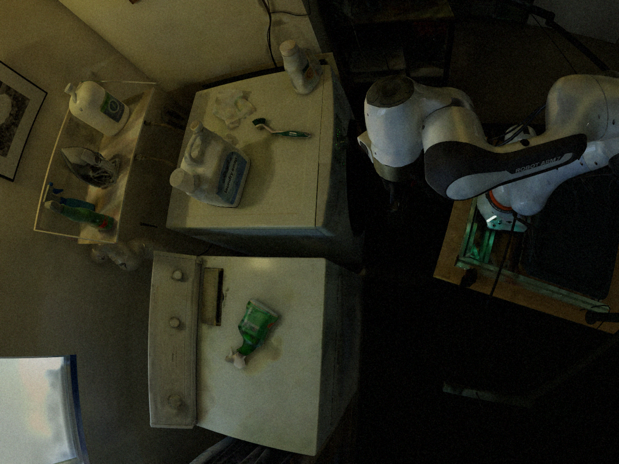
[INFO] distance the large white detergent jug at 224,186 to the gallon jug at 89,100: 622 millimetres.
[INFO] closest between the white appliance at 343,370 and the gallon jug at 89,100: The gallon jug.
[INFO] Euclidean the white appliance at 343,370–the green bottle at 104,223: 1140 millimetres.
[INFO] the green bottle at 104,223 range from camera: 853 millimetres.
[INFO] pixel 199,192 → the scrub brush at 260,123 length: 369 millimetres.
[INFO] estimated depth of the scrub brush at 260,123: 1085 millimetres.
[INFO] less depth (pixel 488,180 vs pixel 88,221): Pixel 488,180.
